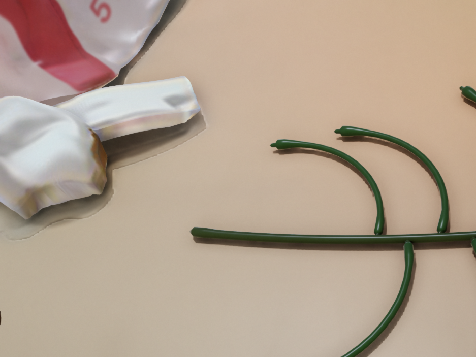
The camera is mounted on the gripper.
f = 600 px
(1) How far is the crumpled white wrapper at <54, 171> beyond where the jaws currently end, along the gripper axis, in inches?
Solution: The fingertips would draw even with the crumpled white wrapper at <54, 171> after a forward move of 4.8 inches.
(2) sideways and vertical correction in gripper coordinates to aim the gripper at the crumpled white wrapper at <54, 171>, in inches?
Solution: In gripper coordinates, pointing the fingers straight at the crumpled white wrapper at <54, 171> calls for a shift of 3.0 inches to the left and 1.1 inches down.
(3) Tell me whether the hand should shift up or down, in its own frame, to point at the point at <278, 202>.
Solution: In the tool frame, pointing straight at the point at <278, 202> requires the gripper to move down.
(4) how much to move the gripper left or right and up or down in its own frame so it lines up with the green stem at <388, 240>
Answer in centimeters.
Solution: The alignment correction needed for the green stem at <388, 240> in the tool frame is 2.6 centimeters to the right and 3.3 centimeters down.
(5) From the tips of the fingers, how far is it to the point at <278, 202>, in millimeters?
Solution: The straight-line distance between the gripper tips and the point at <278, 202> is 112 millimeters.
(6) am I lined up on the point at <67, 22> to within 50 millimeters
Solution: Nope.
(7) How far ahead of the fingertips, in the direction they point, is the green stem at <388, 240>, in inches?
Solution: The green stem at <388, 240> lies ahead of the gripper tips, along the gripper axis, by 3.1 inches.
